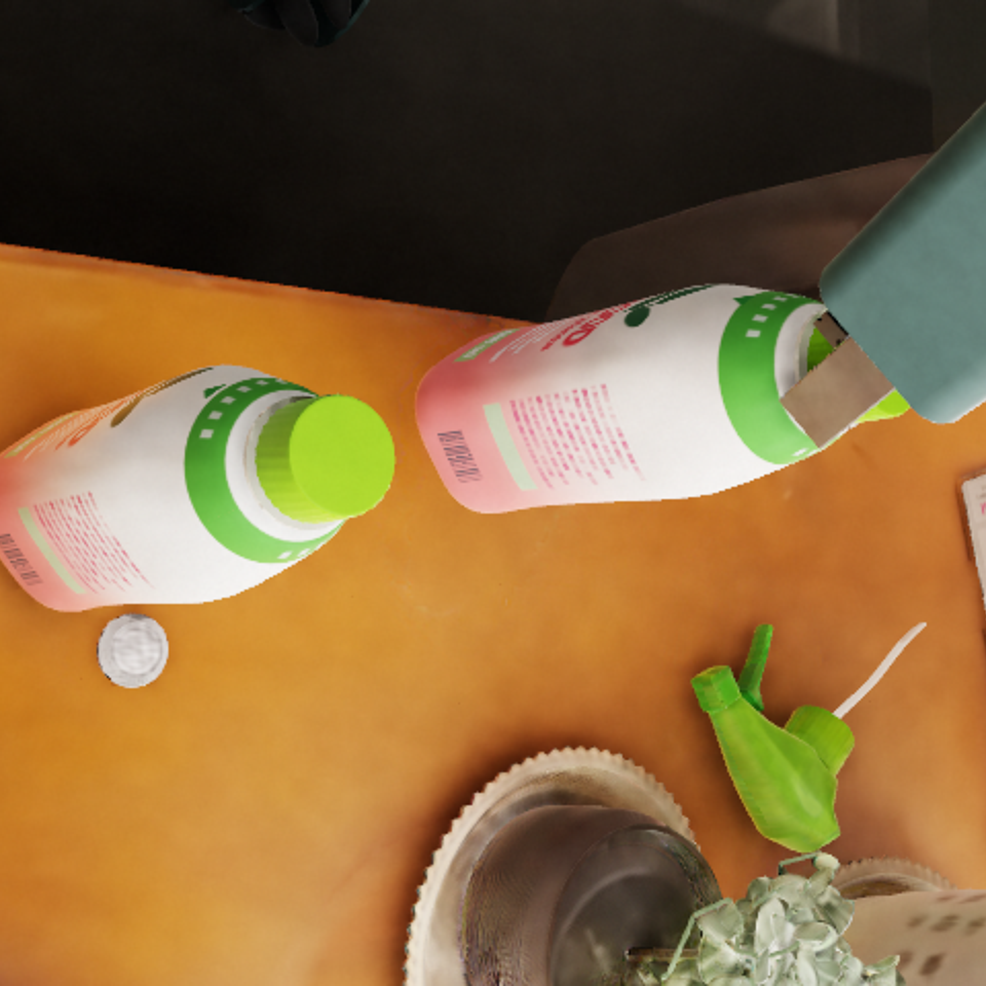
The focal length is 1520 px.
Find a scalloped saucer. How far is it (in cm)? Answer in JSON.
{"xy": [436, 906], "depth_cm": 59.1}
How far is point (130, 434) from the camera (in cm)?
40.1
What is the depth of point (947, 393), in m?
0.309
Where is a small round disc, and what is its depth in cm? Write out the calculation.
Position in the image: (114, 625)
Opposite edges: (132, 614), (132, 688)
Apparent size = 688 - 614 = 74 px
True size ~ 2.5 cm
Distance from the camera = focal length * true size / apparent size = 1520 * 2.5 / 74 = 51.4 cm
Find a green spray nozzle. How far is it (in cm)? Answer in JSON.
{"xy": [767, 785], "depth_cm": 67.5}
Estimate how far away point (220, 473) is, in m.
0.379
